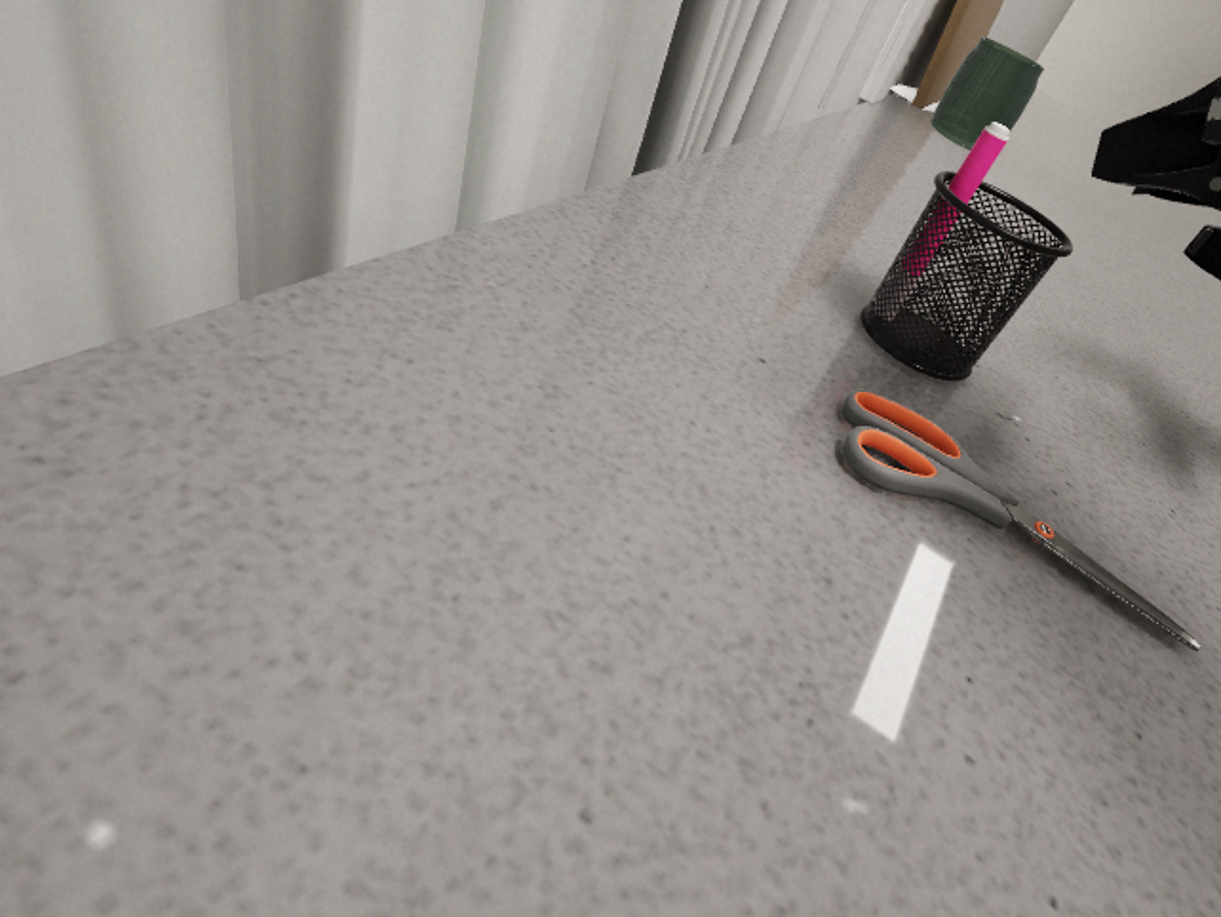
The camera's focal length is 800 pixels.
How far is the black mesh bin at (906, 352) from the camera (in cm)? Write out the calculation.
True size ~ 13.1 cm
Opposite edges: (917, 370), (1013, 196)
Size in pixels = sqrt((1013 - 917)**2 + (370 - 196)**2) = 199 px
Distance = focal length * true size / size in pixels = 800 * 13.1 / 199 = 52.7 cm
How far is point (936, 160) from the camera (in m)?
0.986
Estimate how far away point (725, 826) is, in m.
0.234
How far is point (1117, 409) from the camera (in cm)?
59.5
